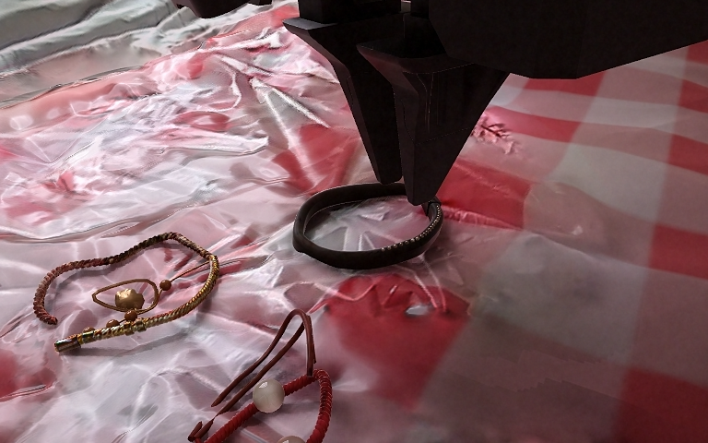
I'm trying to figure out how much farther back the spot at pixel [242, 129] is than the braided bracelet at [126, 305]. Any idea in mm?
180 mm
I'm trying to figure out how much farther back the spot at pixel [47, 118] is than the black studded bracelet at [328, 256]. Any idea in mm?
191 mm
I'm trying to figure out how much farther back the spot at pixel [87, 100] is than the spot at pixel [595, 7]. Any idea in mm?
347 mm
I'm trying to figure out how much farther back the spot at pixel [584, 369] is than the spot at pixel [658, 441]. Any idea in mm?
24 mm
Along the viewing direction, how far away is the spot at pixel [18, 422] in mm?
161 mm
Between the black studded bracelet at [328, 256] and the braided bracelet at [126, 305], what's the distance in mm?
89 mm
